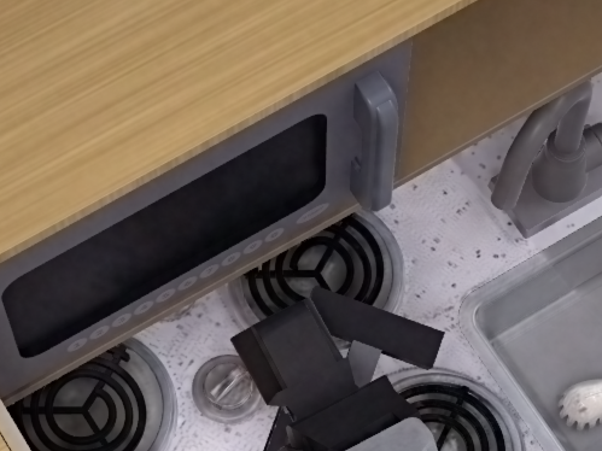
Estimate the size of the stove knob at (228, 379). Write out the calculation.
Real span: about 3.6 cm
Endpoints: (228, 362), (228, 410)
Span in the image = 410 - 362 = 48 px
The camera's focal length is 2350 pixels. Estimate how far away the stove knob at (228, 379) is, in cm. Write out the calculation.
Depth = focal length * real span / span in the image = 2350 * 3.6 / 48 = 176.2 cm
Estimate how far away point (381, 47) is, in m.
1.345
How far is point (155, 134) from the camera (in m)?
1.322
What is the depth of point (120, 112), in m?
1.327
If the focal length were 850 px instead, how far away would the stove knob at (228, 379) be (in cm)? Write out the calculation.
Depth = focal length * real span / span in the image = 850 * 3.6 / 48 = 63.8 cm
